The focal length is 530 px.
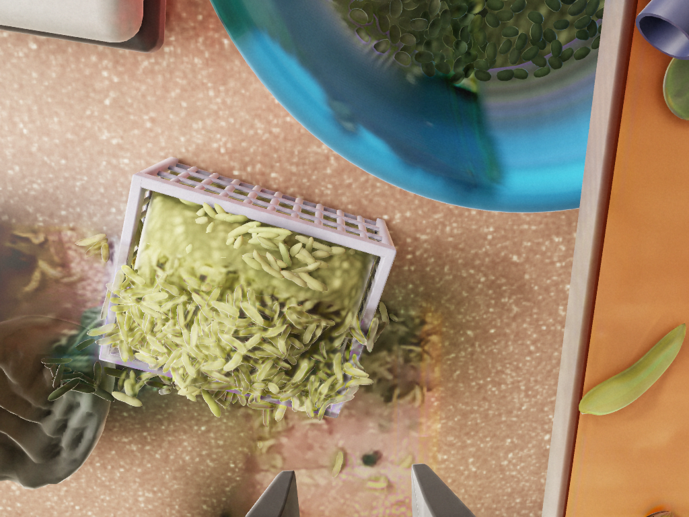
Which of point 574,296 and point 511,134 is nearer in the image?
point 574,296

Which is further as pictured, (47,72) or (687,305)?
(47,72)

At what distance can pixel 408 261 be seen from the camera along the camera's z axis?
0.98 m

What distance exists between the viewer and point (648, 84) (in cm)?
15.4

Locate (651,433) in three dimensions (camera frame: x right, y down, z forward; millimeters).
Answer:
(113, 64, 194)

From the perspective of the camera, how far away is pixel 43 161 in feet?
2.98

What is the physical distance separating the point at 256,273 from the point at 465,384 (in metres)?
0.55

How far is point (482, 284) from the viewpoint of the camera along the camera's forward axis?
1.00 m

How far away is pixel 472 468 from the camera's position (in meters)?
1.14

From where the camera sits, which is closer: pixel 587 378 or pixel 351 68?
pixel 587 378

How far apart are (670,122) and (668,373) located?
3.43 inches

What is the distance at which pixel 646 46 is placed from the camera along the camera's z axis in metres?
0.15

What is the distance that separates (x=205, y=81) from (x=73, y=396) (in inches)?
22.29

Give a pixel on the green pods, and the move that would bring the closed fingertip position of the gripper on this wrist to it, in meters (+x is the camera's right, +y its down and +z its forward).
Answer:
(212, 270), offset (-0.186, -0.031, 0.627)

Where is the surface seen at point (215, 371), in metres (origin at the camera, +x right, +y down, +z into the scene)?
(-0.185, 0.162, 0.759)

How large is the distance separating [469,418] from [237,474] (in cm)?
50.4

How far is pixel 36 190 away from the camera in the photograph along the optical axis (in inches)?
36.32

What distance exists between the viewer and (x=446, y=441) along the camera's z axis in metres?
1.11

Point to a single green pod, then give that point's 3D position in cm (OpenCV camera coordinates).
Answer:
[630, 384], at (9.9, 4.3, 18.3)
